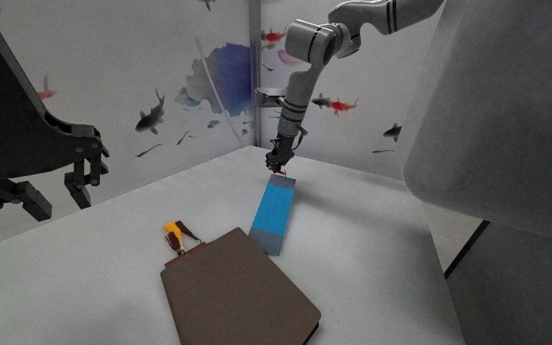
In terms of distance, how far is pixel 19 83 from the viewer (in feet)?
0.346

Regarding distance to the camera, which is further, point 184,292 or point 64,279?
point 64,279

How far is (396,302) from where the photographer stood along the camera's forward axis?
0.262m

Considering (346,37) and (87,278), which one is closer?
(87,278)

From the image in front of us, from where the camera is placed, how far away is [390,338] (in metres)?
0.224

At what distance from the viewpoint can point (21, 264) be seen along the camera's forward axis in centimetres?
29.7

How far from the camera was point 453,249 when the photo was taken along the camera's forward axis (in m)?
1.283

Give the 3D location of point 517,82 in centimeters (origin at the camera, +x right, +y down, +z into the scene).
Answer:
(16.8, -6.3, 11.9)

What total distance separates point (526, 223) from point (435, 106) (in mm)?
129

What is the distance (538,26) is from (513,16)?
0.052 ft

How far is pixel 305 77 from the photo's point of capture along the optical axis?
1.087 ft

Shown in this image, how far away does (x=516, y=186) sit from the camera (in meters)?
0.143

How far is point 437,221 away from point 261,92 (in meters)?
1.982

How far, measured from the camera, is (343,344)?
21.7 cm

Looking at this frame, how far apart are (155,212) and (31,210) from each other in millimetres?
305

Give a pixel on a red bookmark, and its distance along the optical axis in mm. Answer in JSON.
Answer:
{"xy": [172, 237], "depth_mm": 352}

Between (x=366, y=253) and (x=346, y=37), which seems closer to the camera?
(x=366, y=253)

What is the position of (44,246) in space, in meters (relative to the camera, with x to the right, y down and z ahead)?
(-0.445, 0.143, 0.328)
